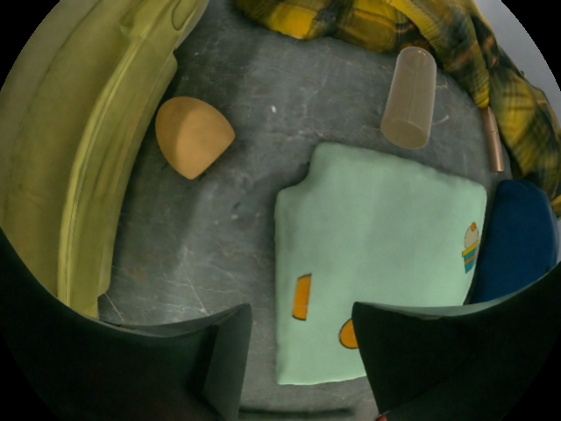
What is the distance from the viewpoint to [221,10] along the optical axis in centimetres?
12.2

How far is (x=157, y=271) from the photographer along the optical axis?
124 mm

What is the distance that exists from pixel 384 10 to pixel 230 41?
0.124m

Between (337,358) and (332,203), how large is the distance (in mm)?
121

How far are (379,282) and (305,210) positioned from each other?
7.7 centimetres

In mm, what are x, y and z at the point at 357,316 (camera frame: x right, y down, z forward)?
(37, 51, 88)

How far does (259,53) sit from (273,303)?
0.595 ft

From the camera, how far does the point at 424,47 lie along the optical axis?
0.370ft

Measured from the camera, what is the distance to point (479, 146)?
152 mm

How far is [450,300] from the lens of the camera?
14.3 centimetres

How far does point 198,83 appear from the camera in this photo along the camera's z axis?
4.86 inches

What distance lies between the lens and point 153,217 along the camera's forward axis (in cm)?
12.3

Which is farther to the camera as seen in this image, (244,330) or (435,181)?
(435,181)

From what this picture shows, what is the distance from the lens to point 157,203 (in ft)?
0.404

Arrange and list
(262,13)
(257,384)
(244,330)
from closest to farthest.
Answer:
1. (244,330)
2. (262,13)
3. (257,384)

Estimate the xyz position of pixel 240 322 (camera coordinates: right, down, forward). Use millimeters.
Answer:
(-16, 44, 73)

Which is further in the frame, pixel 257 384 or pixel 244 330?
pixel 257 384
